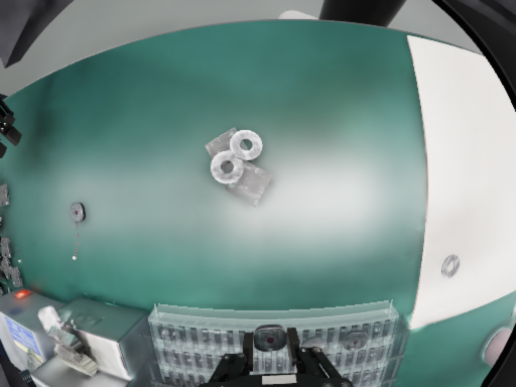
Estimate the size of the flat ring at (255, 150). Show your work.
Real span: about 3.3 cm
Edge pixels: (229, 145), (261, 145)
Span in pixels = 261 - 229 = 32 px
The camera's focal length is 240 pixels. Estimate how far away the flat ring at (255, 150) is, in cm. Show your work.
Distance from the camera = focal length * real span / span in pixels = 240 * 3.3 / 32 = 24.8 cm
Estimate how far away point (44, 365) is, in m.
0.164
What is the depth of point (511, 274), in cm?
23.4
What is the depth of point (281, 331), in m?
0.169
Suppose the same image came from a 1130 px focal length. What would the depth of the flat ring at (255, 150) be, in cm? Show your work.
Distance from the camera = focal length * real span / span in pixels = 1130 * 3.3 / 32 = 116.5 cm
